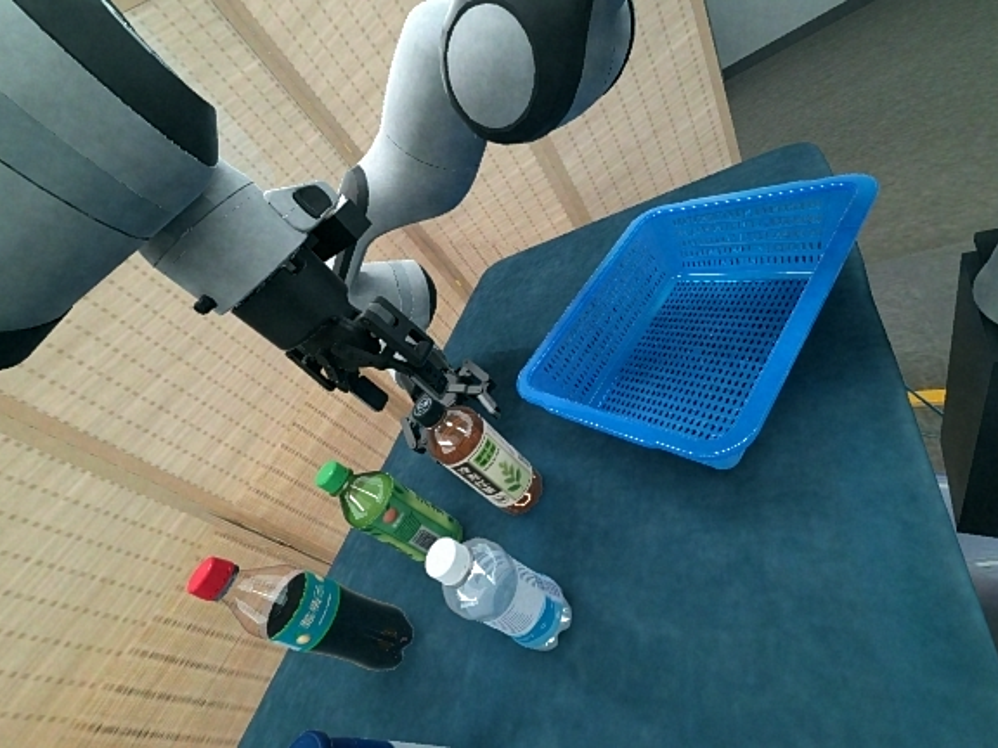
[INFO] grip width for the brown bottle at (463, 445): 6.4 centimetres
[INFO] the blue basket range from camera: 36.2 centimetres
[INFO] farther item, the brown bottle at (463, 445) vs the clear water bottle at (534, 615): The brown bottle
